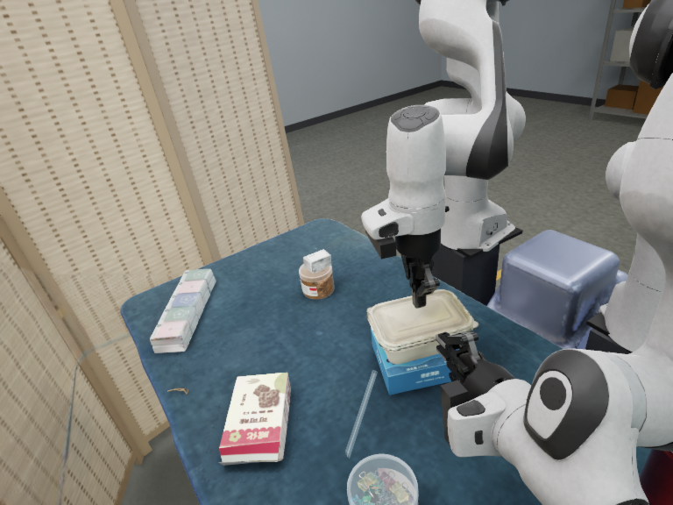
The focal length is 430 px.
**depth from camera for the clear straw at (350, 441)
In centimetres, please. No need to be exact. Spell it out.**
seventy-three centimetres

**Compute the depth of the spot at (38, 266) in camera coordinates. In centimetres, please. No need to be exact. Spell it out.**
one hundred nineteen centimetres

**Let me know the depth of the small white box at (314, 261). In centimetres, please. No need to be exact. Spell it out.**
one hundred five centimetres

